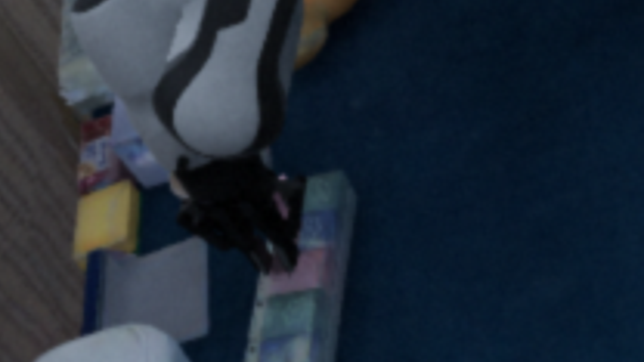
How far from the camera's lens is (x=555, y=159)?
4.564 ft

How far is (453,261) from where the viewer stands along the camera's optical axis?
4.424 feet

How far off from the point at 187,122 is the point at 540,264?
440 millimetres

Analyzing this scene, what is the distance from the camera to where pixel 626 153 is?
1357 mm

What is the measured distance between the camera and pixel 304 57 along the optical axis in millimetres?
1647

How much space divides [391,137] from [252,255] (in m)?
0.307

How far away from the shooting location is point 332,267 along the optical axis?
136.4cm

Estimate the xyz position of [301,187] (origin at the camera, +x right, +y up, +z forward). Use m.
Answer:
(-0.018, -0.006, 1.215)

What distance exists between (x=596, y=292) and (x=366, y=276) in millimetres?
242

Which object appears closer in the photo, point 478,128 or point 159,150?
point 159,150

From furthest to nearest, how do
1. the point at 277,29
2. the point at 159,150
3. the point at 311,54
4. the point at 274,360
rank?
the point at 311,54
the point at 274,360
the point at 159,150
the point at 277,29

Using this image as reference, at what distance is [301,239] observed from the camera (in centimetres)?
139.0

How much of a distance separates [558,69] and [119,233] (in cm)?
51.9

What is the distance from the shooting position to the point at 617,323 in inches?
47.80

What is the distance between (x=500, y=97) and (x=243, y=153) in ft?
1.755

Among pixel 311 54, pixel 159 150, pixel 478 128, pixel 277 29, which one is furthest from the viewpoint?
pixel 311 54

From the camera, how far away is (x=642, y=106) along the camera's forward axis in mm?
1394

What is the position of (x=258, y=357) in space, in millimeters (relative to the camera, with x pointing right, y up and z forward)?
(-60, -168, 1296)

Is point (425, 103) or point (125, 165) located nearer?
point (425, 103)

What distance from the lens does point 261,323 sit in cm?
132.7

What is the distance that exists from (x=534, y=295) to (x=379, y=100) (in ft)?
1.256

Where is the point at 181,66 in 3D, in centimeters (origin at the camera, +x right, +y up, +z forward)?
(-10.2, 8.3, 99.3)

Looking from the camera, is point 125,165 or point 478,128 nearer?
point 478,128
